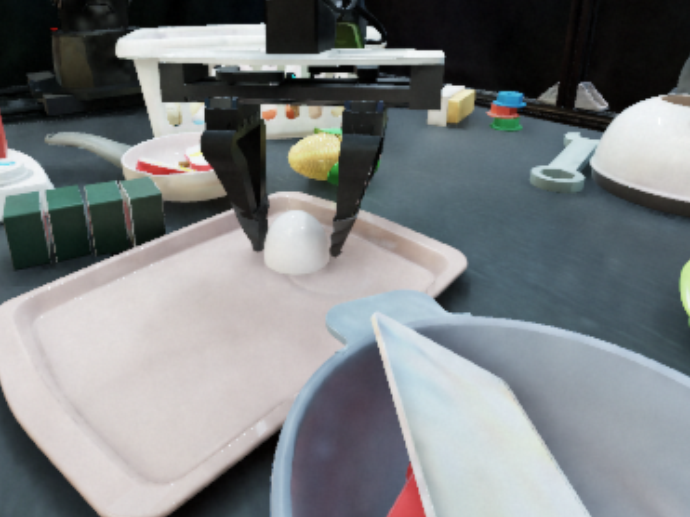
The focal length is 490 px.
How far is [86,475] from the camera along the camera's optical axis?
16.1cm

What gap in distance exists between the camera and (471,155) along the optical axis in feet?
1.61

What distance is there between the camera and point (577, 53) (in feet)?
1.82

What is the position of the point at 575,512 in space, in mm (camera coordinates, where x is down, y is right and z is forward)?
(53, 49, 135)

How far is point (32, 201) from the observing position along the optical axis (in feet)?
0.89

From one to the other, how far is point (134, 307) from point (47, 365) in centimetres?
4.8

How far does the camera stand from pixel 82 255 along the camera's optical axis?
0.29m

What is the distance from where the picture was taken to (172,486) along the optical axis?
0.16 m

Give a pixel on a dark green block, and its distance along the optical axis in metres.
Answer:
(26, 224), 0.263 metres

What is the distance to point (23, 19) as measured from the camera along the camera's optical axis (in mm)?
678

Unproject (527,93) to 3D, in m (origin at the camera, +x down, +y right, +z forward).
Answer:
(-0.224, 0.229, 0.650)

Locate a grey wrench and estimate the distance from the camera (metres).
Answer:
(570, 175), 0.425 metres

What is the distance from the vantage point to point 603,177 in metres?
0.41
